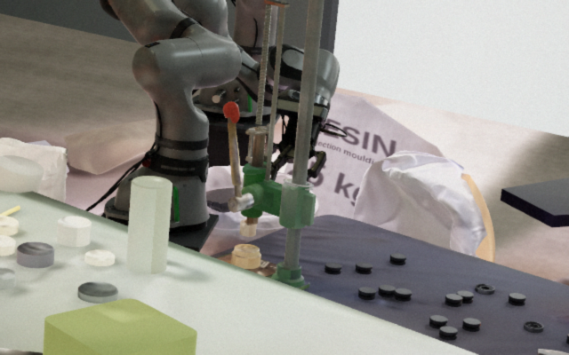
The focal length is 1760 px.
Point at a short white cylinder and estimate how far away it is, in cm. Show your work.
Pixel: (71, 231)
Opposite edges: (56, 231), (90, 231)
Apparent span = 90 - 56 = 34 px
Physical span ~ 5.8 cm
Depth = focal length * physical span / apparent span = 1760 * 5.8 / 34 = 300.2 cm
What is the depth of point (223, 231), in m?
4.007
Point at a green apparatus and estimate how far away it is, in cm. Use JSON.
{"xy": [293, 198], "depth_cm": 340.9}
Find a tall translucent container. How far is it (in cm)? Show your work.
Pixel: (141, 234)
Opposite edges: (145, 274), (152, 175)
Apparent span = sqrt((152 - 145)**2 + (274 - 175)**2) = 99 px
Physical span ~ 16.6 cm
Depth = focal length * physical span / apparent span = 1760 * 16.6 / 99 = 295.1 cm
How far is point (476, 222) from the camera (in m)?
3.862
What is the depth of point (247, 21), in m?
4.543
